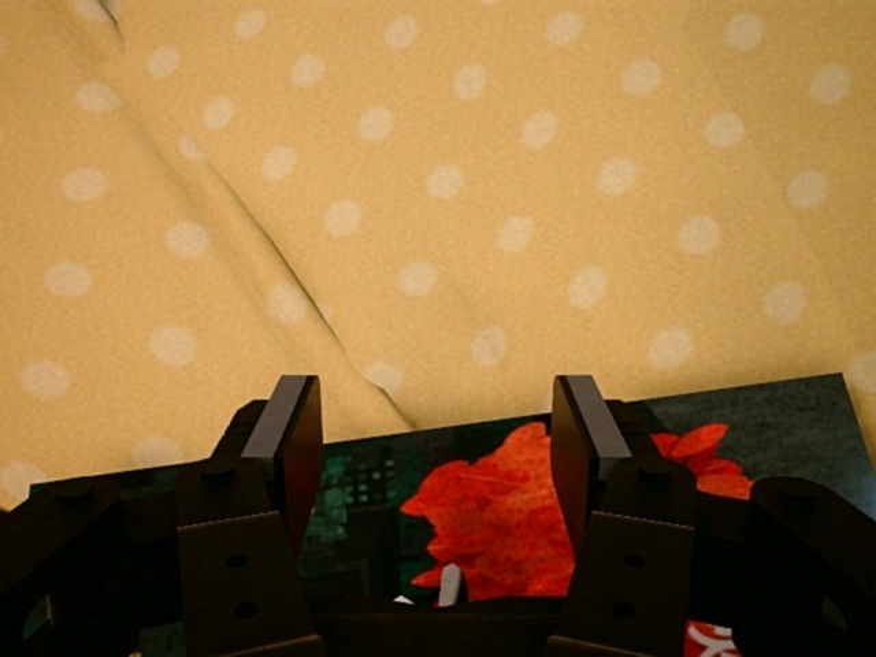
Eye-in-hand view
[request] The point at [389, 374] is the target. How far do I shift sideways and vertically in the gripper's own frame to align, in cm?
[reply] 1.3 to the left, 1.7 down
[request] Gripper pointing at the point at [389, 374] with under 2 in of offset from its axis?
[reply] Yep.
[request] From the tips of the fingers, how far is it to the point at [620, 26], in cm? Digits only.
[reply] 15.4
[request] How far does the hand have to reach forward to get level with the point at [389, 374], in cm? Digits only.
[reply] 7.1
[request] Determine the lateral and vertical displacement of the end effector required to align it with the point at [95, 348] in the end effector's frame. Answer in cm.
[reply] 10.1 to the left, 1.5 down
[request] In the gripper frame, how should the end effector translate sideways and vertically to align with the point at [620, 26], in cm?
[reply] 5.5 to the right, 7.5 up
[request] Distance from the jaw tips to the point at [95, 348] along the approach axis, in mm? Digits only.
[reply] 87
